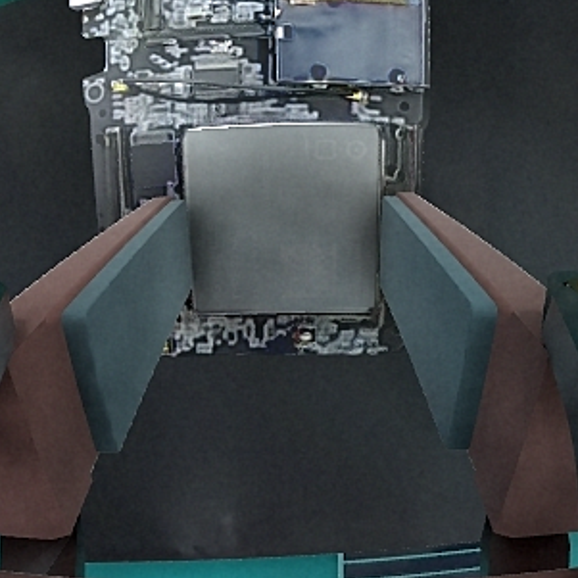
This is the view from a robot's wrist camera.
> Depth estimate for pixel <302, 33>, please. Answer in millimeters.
98
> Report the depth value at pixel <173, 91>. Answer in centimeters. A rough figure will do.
10
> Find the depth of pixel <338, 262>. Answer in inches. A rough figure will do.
4
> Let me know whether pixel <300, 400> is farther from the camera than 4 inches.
yes
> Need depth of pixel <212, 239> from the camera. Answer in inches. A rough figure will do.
4
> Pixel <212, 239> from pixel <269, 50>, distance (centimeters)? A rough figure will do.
4
